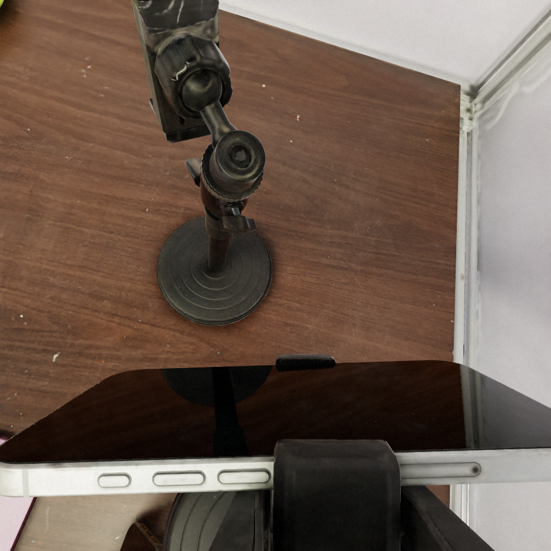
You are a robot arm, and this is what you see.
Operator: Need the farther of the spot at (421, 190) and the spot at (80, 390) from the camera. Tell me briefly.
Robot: The spot at (421, 190), I'd say.
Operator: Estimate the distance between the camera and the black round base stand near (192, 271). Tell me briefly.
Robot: Close to 309 mm.
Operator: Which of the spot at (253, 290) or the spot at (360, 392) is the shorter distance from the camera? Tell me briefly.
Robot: The spot at (360, 392).
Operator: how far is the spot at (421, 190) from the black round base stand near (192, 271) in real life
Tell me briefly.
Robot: That's roughly 294 mm.
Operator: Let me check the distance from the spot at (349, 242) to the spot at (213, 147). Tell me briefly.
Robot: The distance is about 265 mm.
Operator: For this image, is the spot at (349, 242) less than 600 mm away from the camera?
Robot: Yes.
